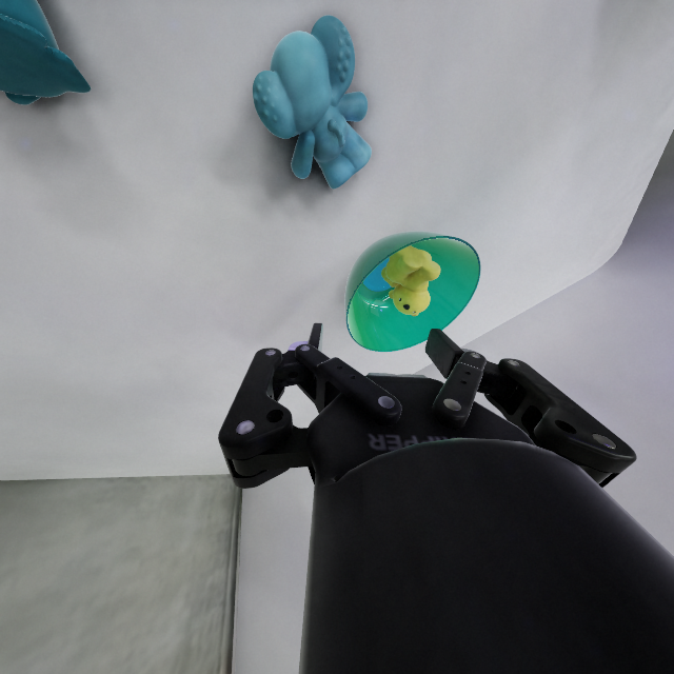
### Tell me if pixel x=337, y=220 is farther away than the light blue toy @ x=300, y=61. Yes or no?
Yes.

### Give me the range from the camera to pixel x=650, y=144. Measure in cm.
24.0 cm.

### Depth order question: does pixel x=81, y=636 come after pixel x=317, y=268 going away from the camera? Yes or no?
Yes.

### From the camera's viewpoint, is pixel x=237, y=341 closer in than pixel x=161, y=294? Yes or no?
No.

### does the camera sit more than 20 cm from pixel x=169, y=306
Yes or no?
Yes.

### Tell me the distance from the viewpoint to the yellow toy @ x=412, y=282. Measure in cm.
24.2 cm.

